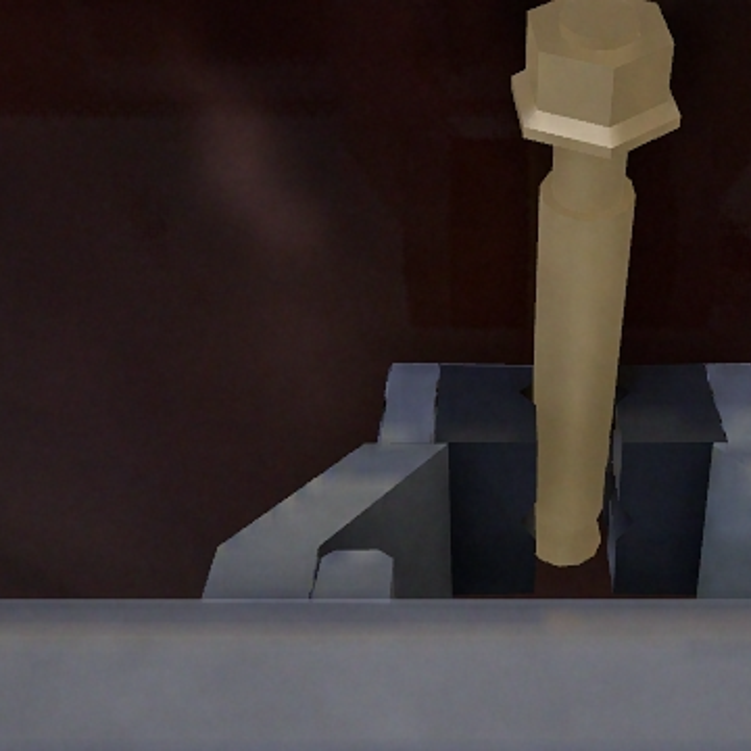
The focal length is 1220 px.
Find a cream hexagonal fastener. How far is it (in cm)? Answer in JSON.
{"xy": [564, 78], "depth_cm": 8.9}
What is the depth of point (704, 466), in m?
0.111
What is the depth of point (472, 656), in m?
0.072
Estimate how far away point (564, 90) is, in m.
0.090
